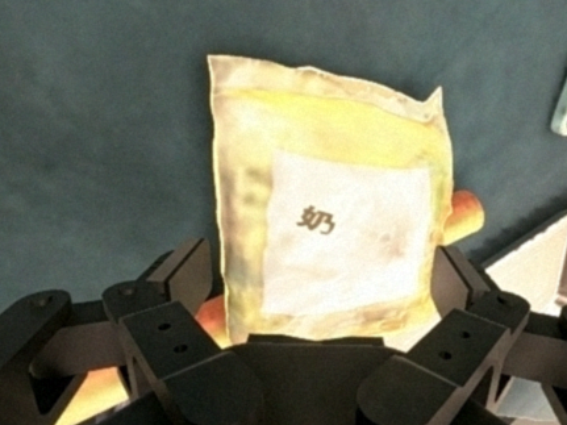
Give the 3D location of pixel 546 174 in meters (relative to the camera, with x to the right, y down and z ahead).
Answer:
(0.190, -0.027, 0.256)

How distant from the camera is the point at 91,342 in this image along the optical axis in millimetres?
104

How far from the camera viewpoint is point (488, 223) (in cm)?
26.0

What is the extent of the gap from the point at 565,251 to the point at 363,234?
29.7 cm

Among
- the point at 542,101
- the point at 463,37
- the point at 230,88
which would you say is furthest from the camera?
the point at 542,101

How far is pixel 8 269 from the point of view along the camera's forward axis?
0.522 feet

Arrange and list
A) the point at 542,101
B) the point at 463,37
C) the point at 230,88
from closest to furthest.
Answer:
1. the point at 230,88
2. the point at 463,37
3. the point at 542,101

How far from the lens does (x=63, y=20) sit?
0.127 meters

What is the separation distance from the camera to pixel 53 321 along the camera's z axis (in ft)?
0.319

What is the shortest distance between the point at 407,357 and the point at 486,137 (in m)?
0.189

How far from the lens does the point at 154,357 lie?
0.073m

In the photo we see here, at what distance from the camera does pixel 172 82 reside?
0.145 metres

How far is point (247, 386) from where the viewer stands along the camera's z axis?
0.061 metres

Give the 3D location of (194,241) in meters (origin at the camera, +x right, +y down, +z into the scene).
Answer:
(-0.030, 0.011, 0.143)

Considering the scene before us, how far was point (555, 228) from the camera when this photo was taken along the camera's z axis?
261 millimetres

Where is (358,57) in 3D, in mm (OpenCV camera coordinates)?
(33, -64, 163)

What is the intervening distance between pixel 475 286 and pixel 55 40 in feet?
0.471

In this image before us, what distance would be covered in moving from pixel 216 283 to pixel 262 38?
11.4 cm

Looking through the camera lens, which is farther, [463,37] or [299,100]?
[463,37]

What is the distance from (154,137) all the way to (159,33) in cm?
3.5

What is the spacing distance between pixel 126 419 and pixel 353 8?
0.151 m

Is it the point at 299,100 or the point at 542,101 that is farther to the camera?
the point at 542,101
